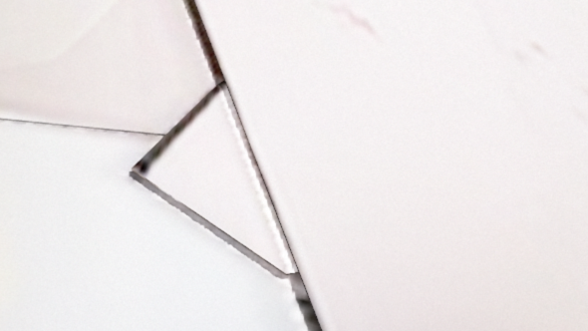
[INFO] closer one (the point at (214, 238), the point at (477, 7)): The point at (214, 238)
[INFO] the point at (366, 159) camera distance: 333 mm
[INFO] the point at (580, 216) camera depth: 329 mm
